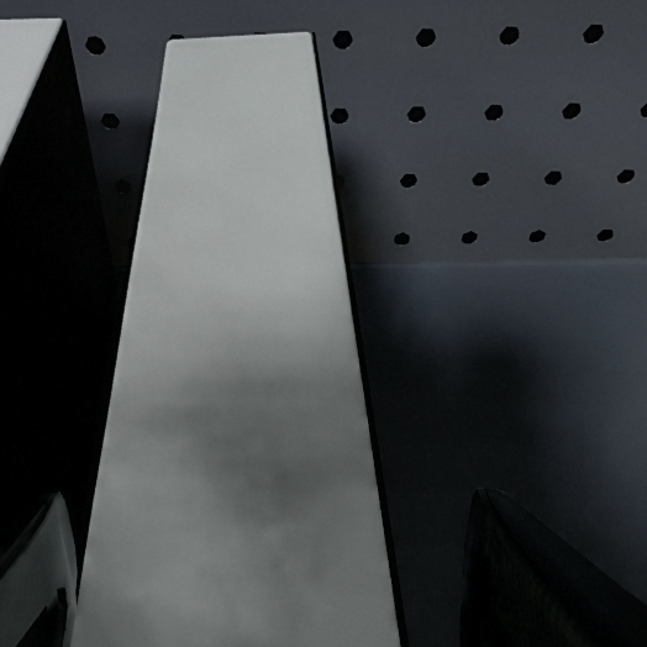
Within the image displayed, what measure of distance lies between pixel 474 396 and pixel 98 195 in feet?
0.408

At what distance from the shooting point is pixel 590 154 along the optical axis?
0.859 feet

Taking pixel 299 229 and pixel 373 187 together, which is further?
pixel 373 187

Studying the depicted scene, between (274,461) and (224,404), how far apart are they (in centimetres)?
1.1

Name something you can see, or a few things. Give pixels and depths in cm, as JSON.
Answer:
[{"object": "white box", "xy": [252, 608], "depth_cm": 7.4}]

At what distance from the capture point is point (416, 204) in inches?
10.72

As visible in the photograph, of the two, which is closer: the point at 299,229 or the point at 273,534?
the point at 273,534

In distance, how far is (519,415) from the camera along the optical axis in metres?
0.219

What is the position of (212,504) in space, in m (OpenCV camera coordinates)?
(-0.012, 0.020, 0.082)

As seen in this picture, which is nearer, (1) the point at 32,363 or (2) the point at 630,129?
(1) the point at 32,363

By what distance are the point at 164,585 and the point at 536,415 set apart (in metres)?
0.164

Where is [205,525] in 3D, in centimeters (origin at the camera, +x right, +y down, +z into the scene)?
(-1.3, 2.2, 8.0)

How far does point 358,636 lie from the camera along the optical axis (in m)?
0.072

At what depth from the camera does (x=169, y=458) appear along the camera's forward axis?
87 millimetres

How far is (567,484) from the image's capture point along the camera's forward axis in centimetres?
20.3

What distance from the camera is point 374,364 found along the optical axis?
231 millimetres

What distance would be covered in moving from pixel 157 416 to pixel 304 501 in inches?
0.86

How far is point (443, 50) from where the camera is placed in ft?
0.766
